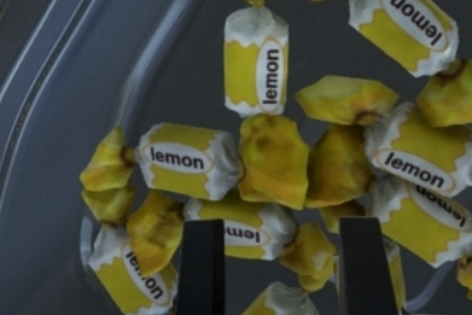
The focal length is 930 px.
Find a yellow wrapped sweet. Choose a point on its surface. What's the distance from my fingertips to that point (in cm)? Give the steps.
Where the fingertips would meet: at (284, 267), depth ≈ 16.5 cm
Yellow wrapped sweet: at (250, 87), depth ≈ 20.7 cm
Forward = object depth − fingertip depth = 20.7 − 16.5 = 4.2 cm
Right of the fingertips ≈ -0.6 cm
Down from the fingertips ≈ -3.2 cm
Total distance = √(forward² + right² + down²) = √(4.2² + (-0.6)² + (-3.2)²) = 5.3 cm
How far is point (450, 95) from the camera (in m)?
0.198
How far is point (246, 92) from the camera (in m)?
0.208
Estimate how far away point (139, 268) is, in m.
0.229
